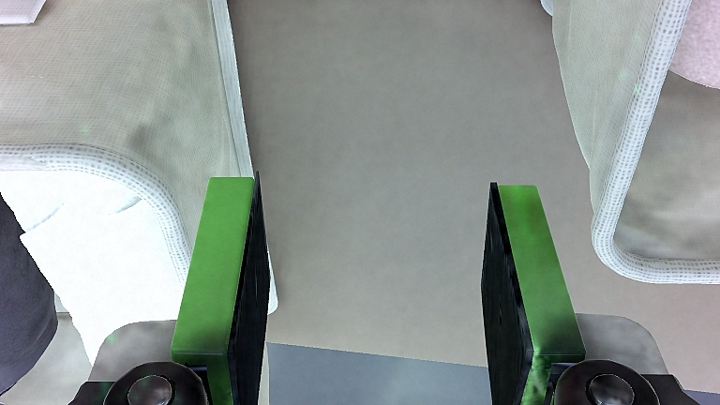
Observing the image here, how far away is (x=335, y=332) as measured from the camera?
53.2cm

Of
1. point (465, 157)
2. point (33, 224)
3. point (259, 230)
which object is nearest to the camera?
point (259, 230)

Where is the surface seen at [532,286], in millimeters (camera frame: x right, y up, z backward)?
(24, -11, -109)

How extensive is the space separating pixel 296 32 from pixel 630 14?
175mm

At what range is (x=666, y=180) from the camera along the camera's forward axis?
0.905 ft

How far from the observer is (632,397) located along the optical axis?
9.1 cm

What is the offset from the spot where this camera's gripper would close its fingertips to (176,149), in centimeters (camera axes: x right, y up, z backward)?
(-5.8, 2.0, -10.4)

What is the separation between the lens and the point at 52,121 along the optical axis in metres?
0.222

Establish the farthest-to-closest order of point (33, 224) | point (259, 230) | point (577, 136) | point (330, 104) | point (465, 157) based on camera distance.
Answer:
point (465, 157) > point (330, 104) > point (33, 224) > point (577, 136) > point (259, 230)

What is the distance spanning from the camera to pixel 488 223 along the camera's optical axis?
0.131 m

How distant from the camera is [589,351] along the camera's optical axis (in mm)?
106

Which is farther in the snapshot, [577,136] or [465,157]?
[465,157]

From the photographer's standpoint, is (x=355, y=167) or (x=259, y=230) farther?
(x=355, y=167)

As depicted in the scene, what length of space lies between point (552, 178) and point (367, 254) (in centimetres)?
11.7

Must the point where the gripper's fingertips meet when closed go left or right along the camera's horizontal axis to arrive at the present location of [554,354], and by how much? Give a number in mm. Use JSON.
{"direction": "right", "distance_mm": 22}

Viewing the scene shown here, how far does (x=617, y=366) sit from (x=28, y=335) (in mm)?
379

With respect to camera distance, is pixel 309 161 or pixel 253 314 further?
pixel 309 161

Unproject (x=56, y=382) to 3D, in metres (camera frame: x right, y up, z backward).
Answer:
(-0.181, -0.108, -0.477)

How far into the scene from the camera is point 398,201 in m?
0.434

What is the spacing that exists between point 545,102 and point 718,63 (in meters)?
0.128

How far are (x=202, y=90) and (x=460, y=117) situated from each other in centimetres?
15.5

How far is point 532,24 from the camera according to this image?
34.8 cm

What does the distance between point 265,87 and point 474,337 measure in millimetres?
249

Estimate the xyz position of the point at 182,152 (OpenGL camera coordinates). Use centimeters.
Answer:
(-5.5, 1.5, -24.7)

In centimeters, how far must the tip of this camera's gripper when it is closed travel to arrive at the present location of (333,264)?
34.2

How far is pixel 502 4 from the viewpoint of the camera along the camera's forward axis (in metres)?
0.340

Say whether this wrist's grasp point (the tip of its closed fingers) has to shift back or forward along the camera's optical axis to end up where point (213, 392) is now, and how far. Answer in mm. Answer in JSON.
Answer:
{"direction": "back", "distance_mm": 33}
